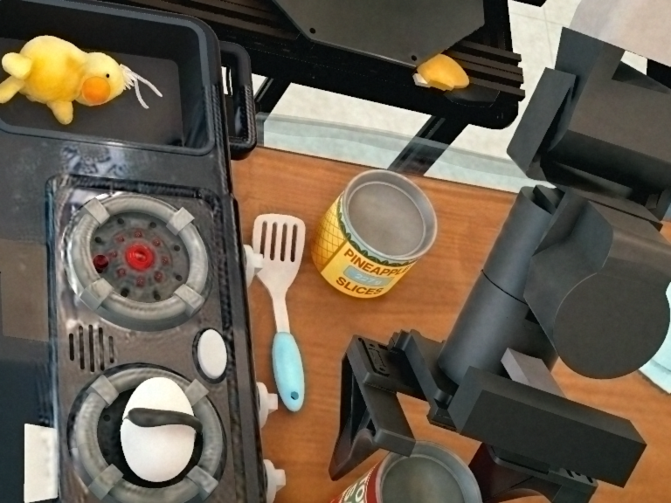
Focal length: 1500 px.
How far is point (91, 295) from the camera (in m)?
0.830
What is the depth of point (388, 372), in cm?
80.1
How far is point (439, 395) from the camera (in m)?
0.760
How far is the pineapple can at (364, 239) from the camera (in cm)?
95.9
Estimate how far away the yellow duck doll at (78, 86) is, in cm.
93.2
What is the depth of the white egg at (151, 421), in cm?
79.0
